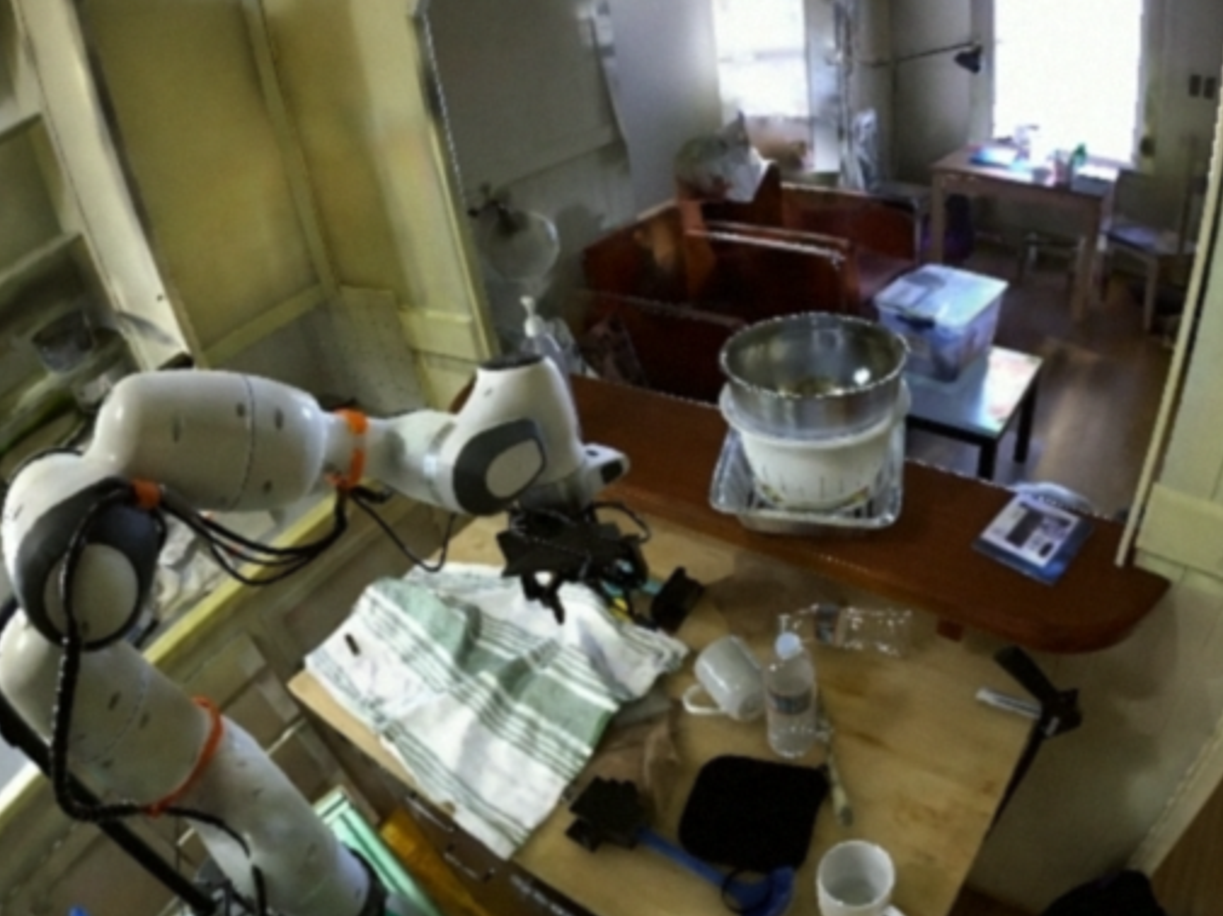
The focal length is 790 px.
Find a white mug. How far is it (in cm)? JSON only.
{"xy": [735, 670], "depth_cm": 104.0}
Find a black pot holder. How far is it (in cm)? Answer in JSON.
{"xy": [776, 815], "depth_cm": 94.9}
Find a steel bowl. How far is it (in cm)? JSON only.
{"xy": [807, 359], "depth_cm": 116.3}
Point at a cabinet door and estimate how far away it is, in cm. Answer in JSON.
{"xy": [95, 163], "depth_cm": 86.9}
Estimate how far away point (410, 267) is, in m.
1.468
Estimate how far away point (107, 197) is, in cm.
91.1
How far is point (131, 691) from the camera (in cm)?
49.0
